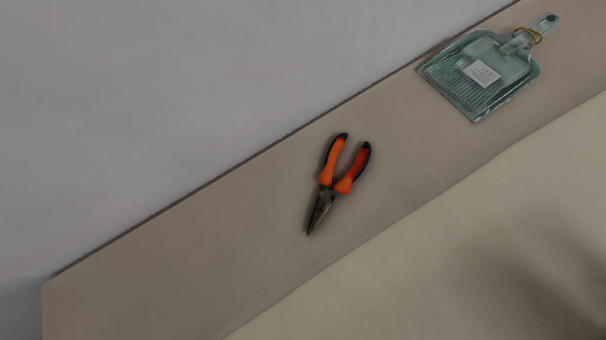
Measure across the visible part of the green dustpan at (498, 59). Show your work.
Physical size: about 12.3 cm
Edges: (477, 28), (519, 91)
Apparent size = sqrt((519 - 477)^2 + (91 - 28)^2) = 76 px
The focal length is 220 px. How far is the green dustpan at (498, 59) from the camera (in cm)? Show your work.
Depth = focal length * physical size / apparent size = 220 * 12.3 / 76 = 35.6 cm
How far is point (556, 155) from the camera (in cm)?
29.9
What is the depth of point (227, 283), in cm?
29.8
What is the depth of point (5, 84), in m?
0.138
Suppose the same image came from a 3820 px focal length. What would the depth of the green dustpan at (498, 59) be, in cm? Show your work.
Depth = focal length * physical size / apparent size = 3820 * 12.3 / 76 = 618.2 cm
